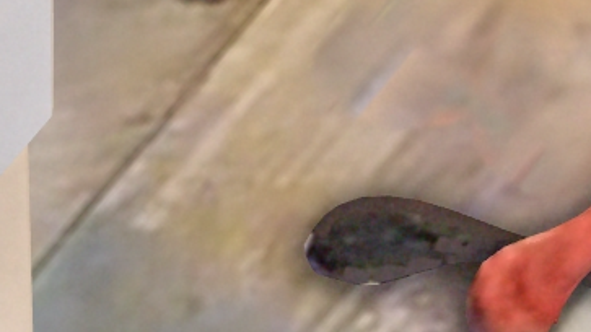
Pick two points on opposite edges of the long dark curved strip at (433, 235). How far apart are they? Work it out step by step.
Physical size ≈ 6.5 cm
Opposite edges: (304, 245), (506, 230)
Apparent size = √((506 - 304)² + (245 - 230)²) = 203 px
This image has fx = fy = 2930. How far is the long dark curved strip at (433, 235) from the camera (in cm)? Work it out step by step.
Depth = focal length · physical size / apparent size = 2930 · 6.5 / 203 = 93.8 cm
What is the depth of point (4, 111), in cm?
16.1
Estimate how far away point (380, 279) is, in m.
0.921
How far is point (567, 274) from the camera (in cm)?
92.0
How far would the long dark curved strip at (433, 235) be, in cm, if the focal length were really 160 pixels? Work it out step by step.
Depth = focal length · physical size / apparent size = 160 · 6.5 / 203 = 5.1 cm
